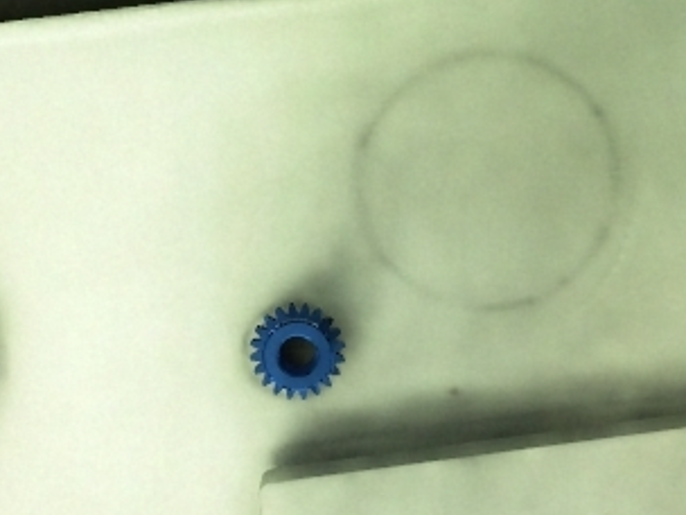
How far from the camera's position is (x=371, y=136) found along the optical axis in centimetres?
19.7

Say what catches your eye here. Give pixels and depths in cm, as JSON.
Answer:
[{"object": "small blue gear", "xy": [301, 378], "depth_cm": 17.3}]

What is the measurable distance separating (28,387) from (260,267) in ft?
0.20

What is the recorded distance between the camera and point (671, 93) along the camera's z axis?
201 mm

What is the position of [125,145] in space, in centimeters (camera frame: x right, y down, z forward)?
(-5.1, -2.6, 19.4)

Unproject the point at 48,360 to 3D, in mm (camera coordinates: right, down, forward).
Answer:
(-70, 24, 191)

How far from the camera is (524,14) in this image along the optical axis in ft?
0.66

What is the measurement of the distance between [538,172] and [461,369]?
50 mm

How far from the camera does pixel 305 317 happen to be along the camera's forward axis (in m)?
0.18

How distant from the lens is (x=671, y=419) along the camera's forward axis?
19.5 centimetres

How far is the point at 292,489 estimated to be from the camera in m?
0.18

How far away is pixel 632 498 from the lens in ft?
0.60

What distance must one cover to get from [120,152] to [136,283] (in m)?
0.03

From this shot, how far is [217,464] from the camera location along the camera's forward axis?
192 millimetres
